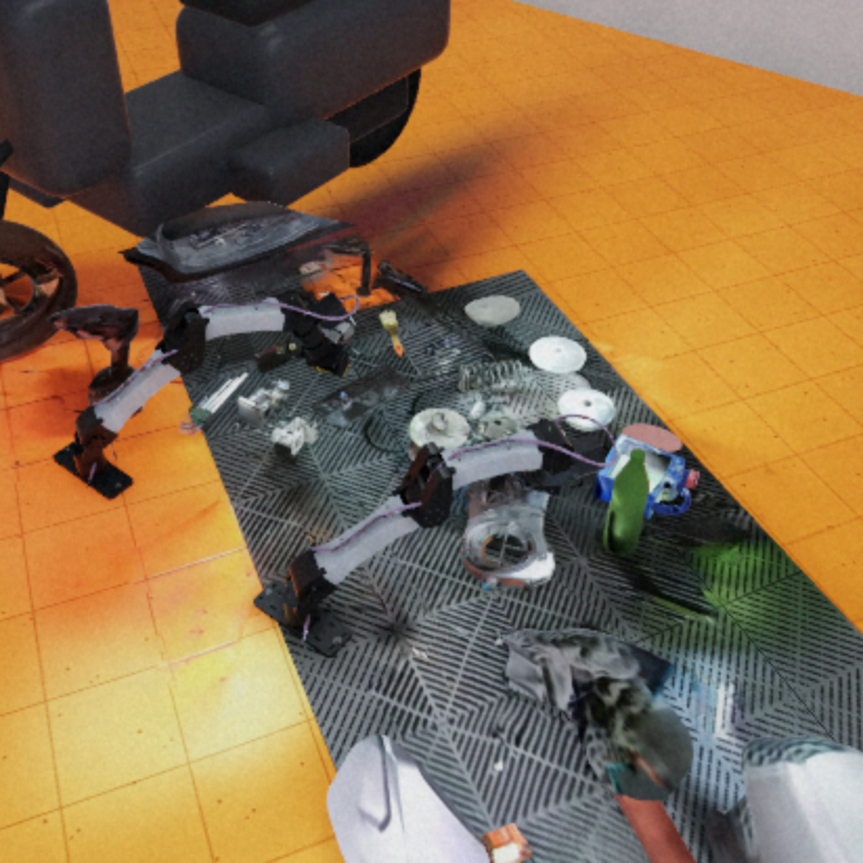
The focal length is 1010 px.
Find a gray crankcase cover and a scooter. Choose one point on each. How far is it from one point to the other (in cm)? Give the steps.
Gray crankcase cover: pixel (524, 520), depth ≈ 208.4 cm
Scooter: pixel (296, 5), depth ≈ 255.8 cm
Difference in the image plane ≈ 131.9 cm
Depth difference = 255.8 − 208.4 = 47.4 cm
Distance = √(difference in the image plane² + depth difference²) = √(131.9² + 47.4²) = 140.2 cm
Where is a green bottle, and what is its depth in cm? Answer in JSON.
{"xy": [616, 533], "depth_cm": 200.6}
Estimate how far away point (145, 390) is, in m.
2.132
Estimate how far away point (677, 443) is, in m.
2.295
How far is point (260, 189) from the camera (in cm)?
250.7
